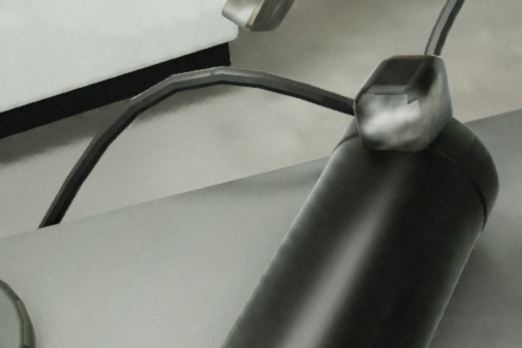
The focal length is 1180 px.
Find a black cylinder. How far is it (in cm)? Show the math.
Pixel: (377, 292)
Edge pixels: (291, 225), (444, 309)
Apparent size = √((444 - 291)² + (309 - 225)²) = 175 px
True size ≈ 3.8 cm
Depth = focal length × true size / apparent size = 1180 × 3.8 / 175 = 25.6 cm
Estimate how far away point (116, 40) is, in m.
1.39
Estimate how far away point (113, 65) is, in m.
1.41
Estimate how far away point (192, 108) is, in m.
1.52
